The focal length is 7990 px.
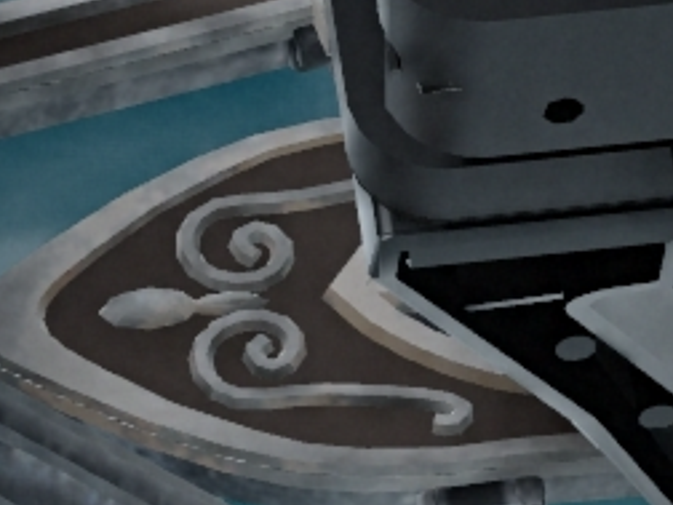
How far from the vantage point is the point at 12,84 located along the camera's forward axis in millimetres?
573

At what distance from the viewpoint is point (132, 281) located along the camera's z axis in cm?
56.4

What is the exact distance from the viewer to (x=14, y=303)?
0.562 meters

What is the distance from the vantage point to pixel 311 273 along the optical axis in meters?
0.565

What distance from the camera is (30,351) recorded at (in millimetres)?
560

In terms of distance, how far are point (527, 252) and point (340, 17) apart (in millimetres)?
18

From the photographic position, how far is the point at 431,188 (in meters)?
0.475

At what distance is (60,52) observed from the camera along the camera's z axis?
1.889 feet

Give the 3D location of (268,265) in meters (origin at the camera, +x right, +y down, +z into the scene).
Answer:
(-0.005, 0.001, 0.564)

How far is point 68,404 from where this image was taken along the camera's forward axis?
559 mm

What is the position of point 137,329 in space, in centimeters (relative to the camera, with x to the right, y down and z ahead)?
(-1.4, 0.5, 56.2)

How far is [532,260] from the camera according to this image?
497 mm

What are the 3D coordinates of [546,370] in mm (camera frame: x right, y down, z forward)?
(13, 8, 513)
